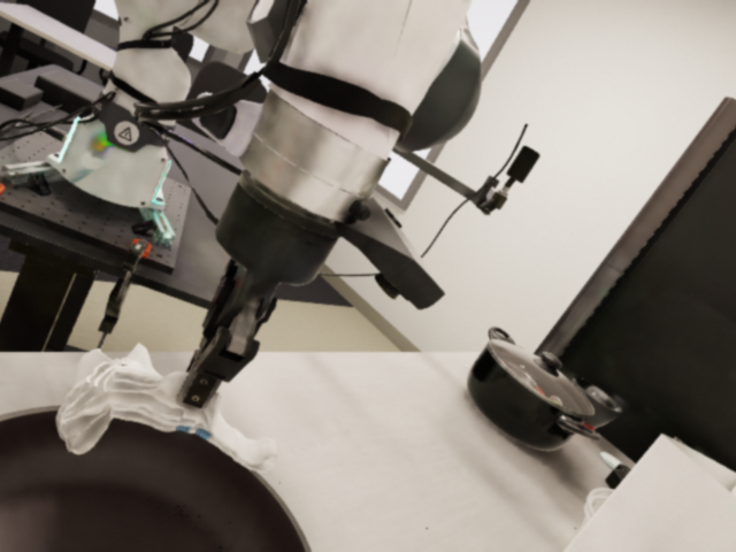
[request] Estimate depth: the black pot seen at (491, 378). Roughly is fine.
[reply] Approx. 108 cm.
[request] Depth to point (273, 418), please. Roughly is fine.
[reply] Approx. 72 cm.
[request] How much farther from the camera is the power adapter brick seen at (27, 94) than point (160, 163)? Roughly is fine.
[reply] Approx. 26 cm.
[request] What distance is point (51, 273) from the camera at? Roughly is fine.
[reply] Approx. 84 cm.
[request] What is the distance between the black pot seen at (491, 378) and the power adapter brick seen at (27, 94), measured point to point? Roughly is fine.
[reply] Approx. 112 cm.
